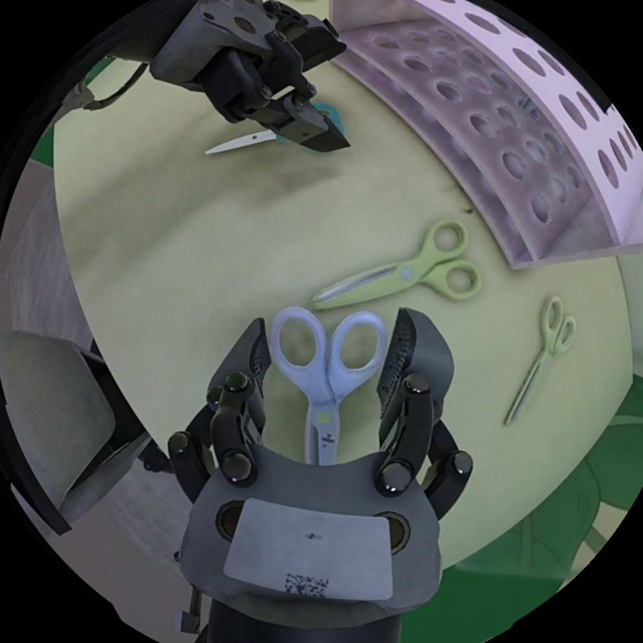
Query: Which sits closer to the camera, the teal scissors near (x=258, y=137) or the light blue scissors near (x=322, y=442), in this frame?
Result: The light blue scissors.
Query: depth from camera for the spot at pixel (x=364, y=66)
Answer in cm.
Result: Roughly 14.8 cm.
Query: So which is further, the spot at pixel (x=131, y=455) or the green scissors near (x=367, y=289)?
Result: The spot at pixel (x=131, y=455).
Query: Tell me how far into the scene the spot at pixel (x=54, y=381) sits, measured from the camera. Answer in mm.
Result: Roughly 143 mm.
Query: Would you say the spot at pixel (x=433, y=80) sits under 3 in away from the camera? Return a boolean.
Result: False
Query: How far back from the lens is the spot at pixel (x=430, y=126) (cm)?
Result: Roughly 15.4 cm.
